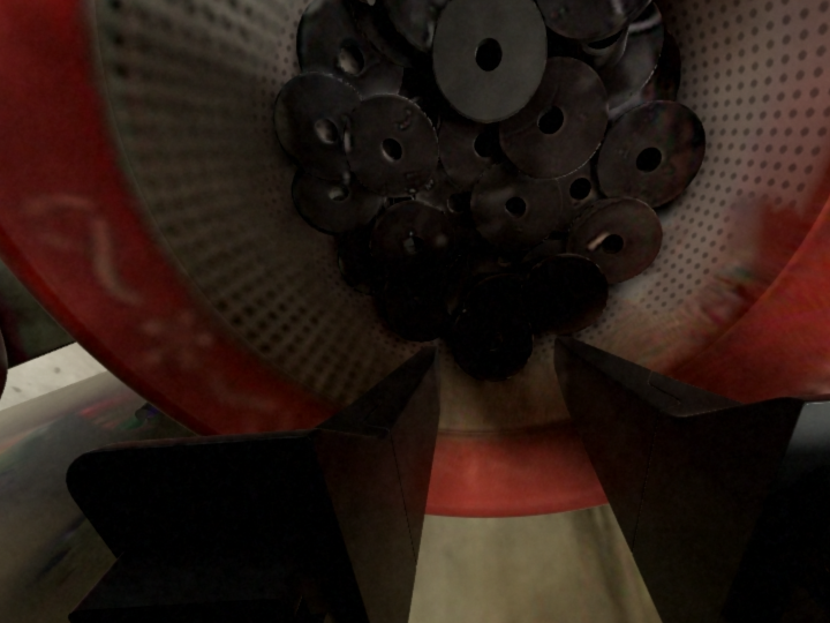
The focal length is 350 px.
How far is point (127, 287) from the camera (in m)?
0.080
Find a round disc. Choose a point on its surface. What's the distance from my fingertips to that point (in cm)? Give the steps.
Where the fingertips would meet: at (497, 358), depth ≈ 11.3 cm
Round disc: at (468, 344), depth ≈ 13.1 cm
Ahead = object depth - fingertip depth = 13.1 - 11.3 = 1.8 cm
Right of the fingertips ≈ -0.9 cm
Down from the fingertips ≈ -0.3 cm
Total distance = √(ahead² + right² + down²) = √(1.8² + (-0.9)² + (-0.3)²) = 2.0 cm
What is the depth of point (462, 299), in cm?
14.2
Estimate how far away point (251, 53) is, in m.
0.097
